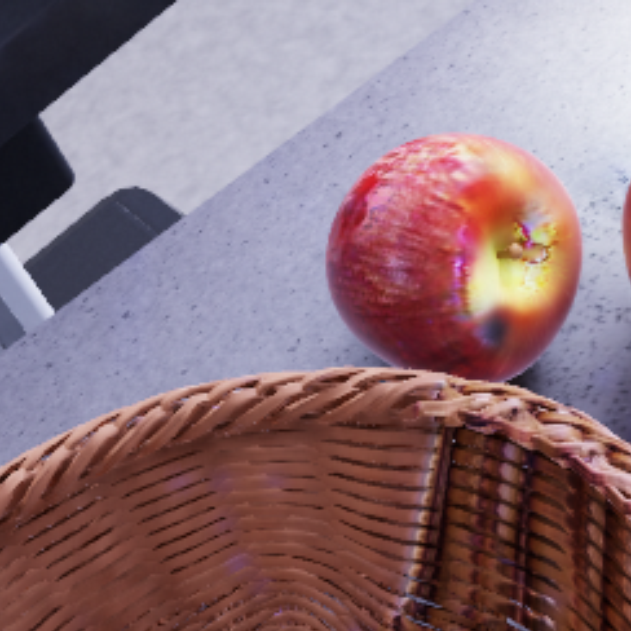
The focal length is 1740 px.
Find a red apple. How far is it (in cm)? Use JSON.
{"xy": [466, 262], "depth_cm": 49.3}
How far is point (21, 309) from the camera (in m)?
1.002
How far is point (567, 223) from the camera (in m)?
0.516
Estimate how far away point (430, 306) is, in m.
0.492
